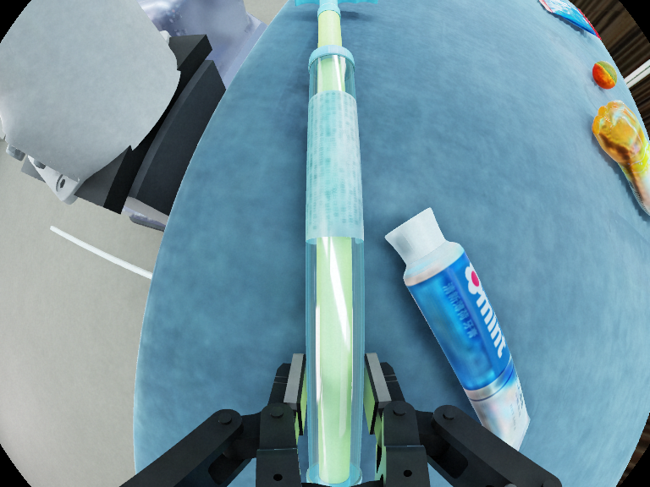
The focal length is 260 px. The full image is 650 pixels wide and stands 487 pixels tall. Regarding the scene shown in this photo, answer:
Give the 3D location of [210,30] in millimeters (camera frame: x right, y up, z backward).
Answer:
(-172, 320, -276)

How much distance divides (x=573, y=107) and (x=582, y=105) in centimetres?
3.8

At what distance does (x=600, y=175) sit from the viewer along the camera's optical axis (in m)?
0.17

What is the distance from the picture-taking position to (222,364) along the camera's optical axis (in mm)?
139

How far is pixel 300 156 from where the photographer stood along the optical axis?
16.2 cm

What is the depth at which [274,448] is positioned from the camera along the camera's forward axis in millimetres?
64

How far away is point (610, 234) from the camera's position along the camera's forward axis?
15.7cm

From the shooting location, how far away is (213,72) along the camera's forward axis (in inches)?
7.55

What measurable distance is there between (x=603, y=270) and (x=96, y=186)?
44.5 centimetres

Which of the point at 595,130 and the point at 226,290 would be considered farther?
the point at 595,130

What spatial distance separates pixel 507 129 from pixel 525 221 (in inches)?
3.18

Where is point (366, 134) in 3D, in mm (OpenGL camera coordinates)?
(28, 74, -165)

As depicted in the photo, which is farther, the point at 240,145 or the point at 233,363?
the point at 240,145

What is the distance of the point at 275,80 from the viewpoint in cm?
17.4

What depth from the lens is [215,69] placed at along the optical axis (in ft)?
0.63

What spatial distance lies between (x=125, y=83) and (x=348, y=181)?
0.16m
